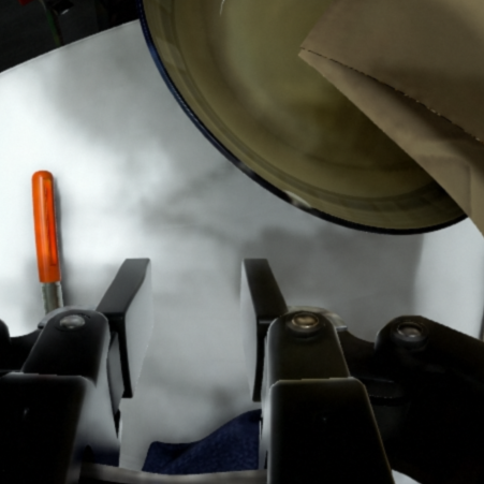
range to the folded brown paper at (468,31) from gripper tips = 14.4 centimetres.
pixel (481,214) side-to-side offset relative to the gripper = Right 11.8 centimetres.
vertical TCP jog to pixel (481,214) in wrist frame = Up 1.4 centimetres.
tool tip to pixel (112,214) = 12.6 centimetres.
